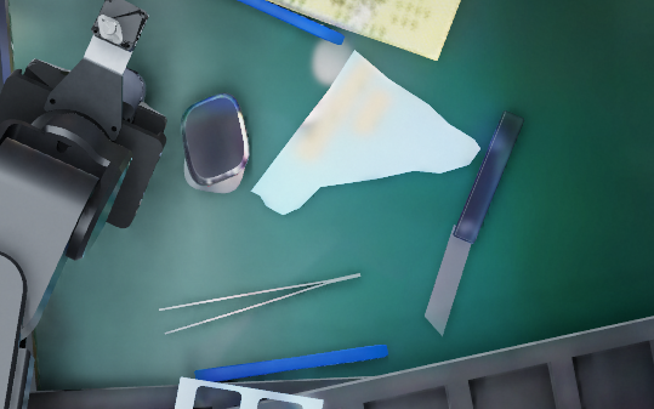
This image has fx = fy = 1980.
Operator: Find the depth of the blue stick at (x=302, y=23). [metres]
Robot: The blue stick at (x=302, y=23) sits about 1.33m away.
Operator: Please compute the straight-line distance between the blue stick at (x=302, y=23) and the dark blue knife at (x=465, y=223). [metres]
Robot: Close to 0.17m.
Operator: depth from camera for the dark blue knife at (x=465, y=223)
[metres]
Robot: It's 1.33m away.
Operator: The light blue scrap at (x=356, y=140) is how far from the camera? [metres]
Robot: Close to 1.33m.
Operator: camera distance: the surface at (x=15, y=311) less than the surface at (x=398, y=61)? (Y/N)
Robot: Y
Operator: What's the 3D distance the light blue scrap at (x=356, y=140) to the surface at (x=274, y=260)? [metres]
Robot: Best guess: 0.10m.
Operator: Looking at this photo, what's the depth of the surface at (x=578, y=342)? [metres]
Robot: It's 1.30m away.
